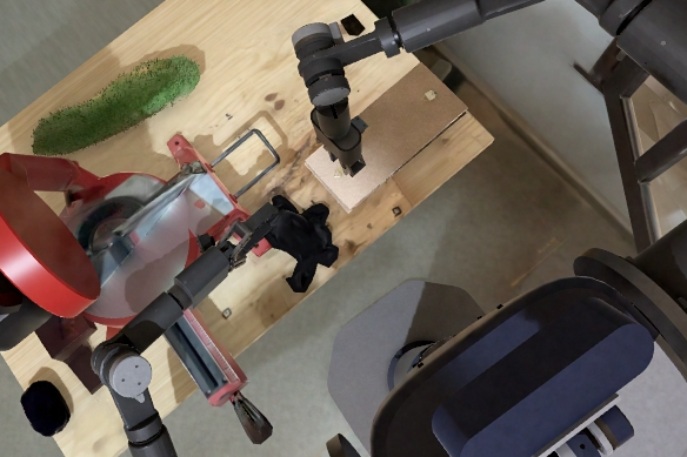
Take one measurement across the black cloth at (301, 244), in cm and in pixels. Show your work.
Actual size ≈ 15.4 cm
Opposite edges: (292, 203), (311, 282)
Apparent size = √((311 − 292)² + (282 − 203)²) = 81 px
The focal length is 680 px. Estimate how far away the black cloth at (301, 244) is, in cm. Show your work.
Distance from the camera = focal length × actual size / apparent size = 680 × 15.4 / 81 = 129.3 cm
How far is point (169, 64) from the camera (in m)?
1.361
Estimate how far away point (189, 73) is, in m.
1.355
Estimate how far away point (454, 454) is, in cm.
44.9
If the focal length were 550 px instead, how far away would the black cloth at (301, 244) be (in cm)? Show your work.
Distance from the camera = focal length × actual size / apparent size = 550 × 15.4 / 81 = 104.6 cm
